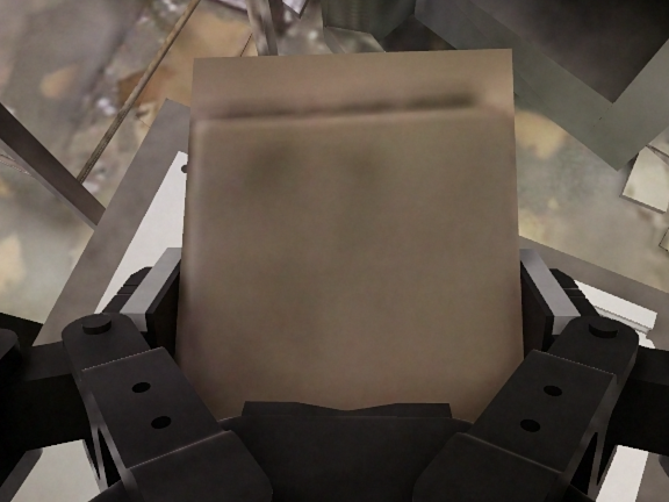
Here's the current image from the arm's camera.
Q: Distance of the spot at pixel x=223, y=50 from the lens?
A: 96.3 centimetres
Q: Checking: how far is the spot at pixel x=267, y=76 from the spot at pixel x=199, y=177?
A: 2.9 centimetres
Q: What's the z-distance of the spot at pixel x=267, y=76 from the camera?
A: 14.6 centimetres
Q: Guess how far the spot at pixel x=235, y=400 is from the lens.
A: 13.1 centimetres
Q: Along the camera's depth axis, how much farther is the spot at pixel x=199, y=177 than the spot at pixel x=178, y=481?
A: 7.5 centimetres
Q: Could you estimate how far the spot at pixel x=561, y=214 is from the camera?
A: 88.7 centimetres
